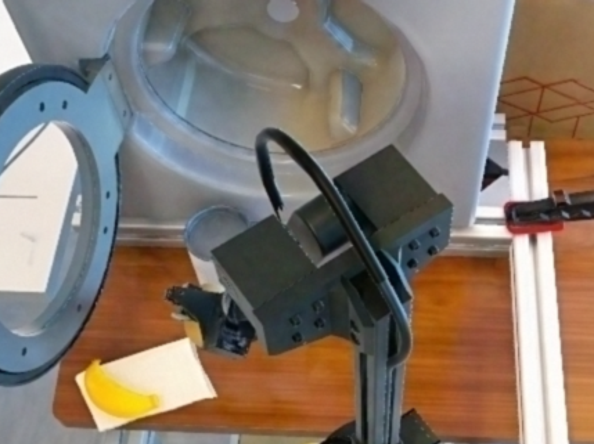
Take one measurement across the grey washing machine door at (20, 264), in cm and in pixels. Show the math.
Real size ≈ 24.6 cm
Edge pixels: (14, 387), (31, 63)
Apparent size = sqrt((31 - 14)^2 + (387 - 63)^2) = 324 px
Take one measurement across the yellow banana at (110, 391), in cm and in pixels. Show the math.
Real size ≈ 7.0 cm
Edge pixels: (84, 375), (146, 413)
Apparent size = sqrt((146 - 84)^2 + (413 - 375)^2) = 73 px
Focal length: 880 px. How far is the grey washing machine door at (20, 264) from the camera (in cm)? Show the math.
Depth = focal length * real size / apparent size = 880 * 24.6 / 324 = 66.8 cm
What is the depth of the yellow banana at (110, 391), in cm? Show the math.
Depth = focal length * real size / apparent size = 880 * 7.0 / 73 = 84.4 cm
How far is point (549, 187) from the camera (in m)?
0.965
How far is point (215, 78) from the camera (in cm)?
87.1
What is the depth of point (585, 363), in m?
0.865
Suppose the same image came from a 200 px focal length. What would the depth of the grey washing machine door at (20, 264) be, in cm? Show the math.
Depth = focal length * real size / apparent size = 200 * 24.6 / 324 = 15.2 cm
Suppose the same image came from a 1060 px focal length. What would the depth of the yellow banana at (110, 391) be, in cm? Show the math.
Depth = focal length * real size / apparent size = 1060 * 7.0 / 73 = 101.6 cm
